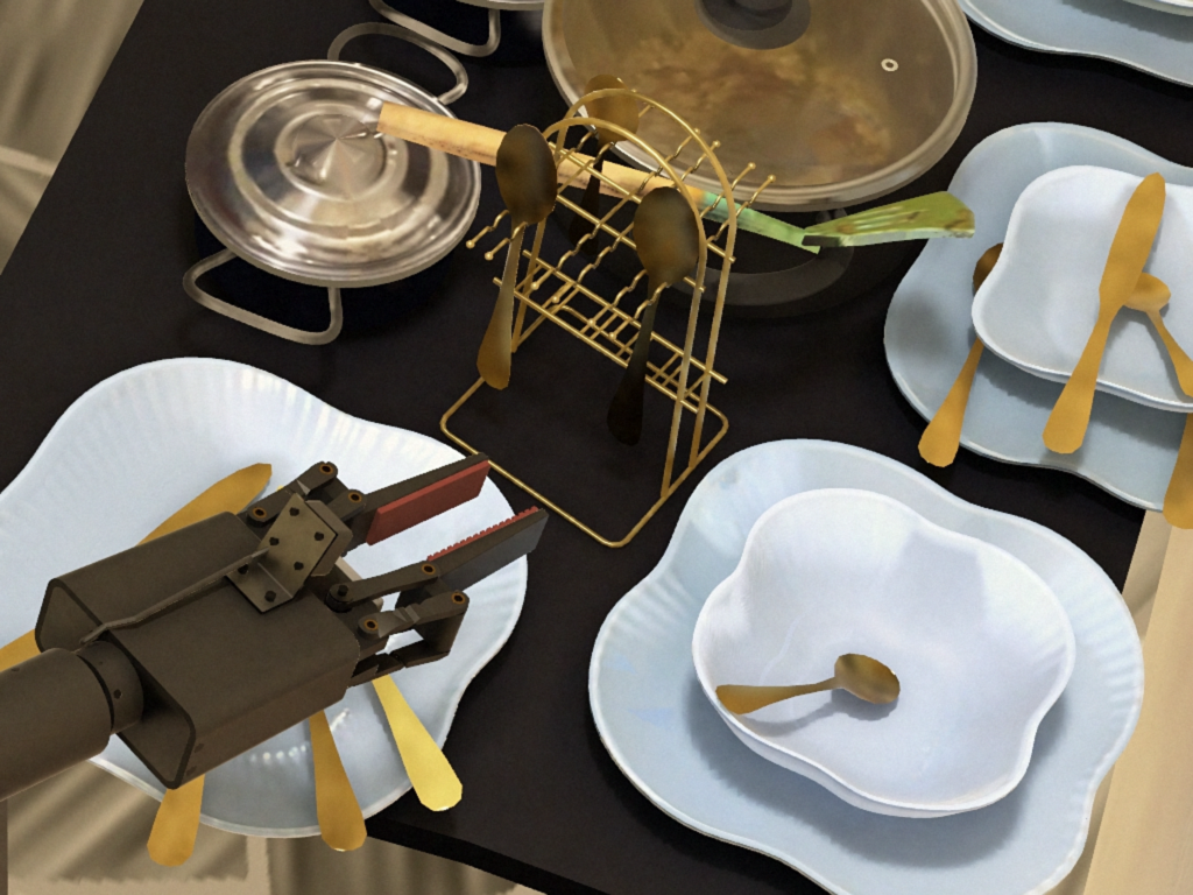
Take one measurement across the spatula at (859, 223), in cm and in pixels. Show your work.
True size: about 11.0 cm
Edge pixels: (754, 232), (973, 214)
Size in the image = sqrt((973 - 754)^2 + (232 - 214)^2) = 220 px
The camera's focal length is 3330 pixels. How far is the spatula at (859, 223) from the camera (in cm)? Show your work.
Depth = focal length * true size / size in the image = 3330 * 11.0 / 220 = 166.5 cm
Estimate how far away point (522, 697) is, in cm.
160.6
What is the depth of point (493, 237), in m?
1.785
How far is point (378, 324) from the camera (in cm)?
172.5
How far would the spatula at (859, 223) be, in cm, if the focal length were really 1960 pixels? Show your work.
Depth = focal length * true size / size in the image = 1960 * 11.0 / 220 = 98.0 cm
